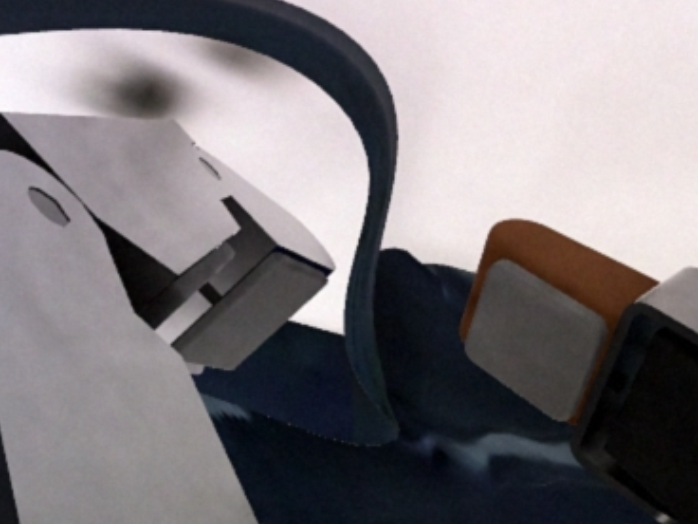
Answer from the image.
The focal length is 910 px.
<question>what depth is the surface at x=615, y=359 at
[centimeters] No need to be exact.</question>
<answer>15 centimeters</answer>
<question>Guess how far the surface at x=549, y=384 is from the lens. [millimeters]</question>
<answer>163 millimeters</answer>
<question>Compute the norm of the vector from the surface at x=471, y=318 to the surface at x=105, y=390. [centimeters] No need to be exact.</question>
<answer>12 centimeters</answer>
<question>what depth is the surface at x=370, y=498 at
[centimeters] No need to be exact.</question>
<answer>25 centimeters</answer>
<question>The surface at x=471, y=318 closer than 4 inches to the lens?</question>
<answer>No</answer>
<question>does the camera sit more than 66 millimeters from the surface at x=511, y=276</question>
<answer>Yes</answer>
